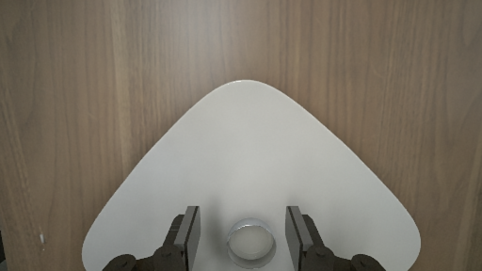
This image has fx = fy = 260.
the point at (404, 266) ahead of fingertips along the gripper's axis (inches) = 1
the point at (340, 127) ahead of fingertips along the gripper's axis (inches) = 2
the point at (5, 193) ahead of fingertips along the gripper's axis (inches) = 2
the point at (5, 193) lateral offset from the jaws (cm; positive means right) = -20
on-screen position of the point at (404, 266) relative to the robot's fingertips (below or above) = below
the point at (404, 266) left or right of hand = right
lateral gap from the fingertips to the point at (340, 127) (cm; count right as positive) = 8
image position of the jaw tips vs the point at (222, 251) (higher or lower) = higher
